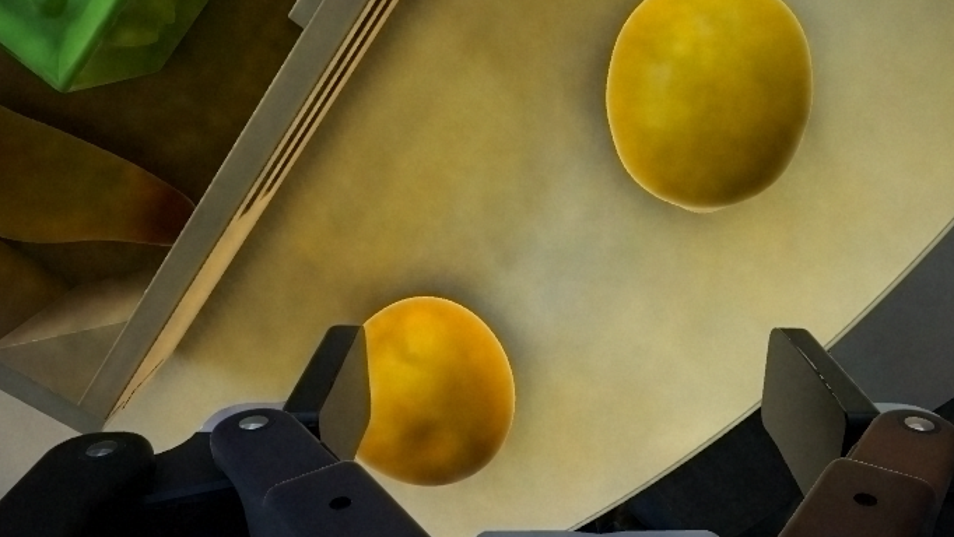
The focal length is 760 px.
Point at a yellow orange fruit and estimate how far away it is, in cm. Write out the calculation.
Location: (414, 407)
Opposite edges: (431, 486), (443, 299)
Span in the image = sqrt((443 - 431)^2 + (486 - 299)^2) = 187 px
Actual span ≈ 5.6 cm
Distance from the camera = focal length * actual span / span in the image = 760 * 5.6 / 187 = 22.8 cm
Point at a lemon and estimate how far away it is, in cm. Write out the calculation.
Location: (693, 143)
Opposite edges: (611, 57), (806, 126)
Span in the image = sqrt((806 - 611)^2 + (126 - 57)^2) = 207 px
Actual span ≈ 5.2 cm
Distance from the camera = focal length * actual span / span in the image = 760 * 5.2 / 207 = 19.1 cm
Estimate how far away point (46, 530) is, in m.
0.09
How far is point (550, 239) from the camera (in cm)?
25.1
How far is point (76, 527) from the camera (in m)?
0.09
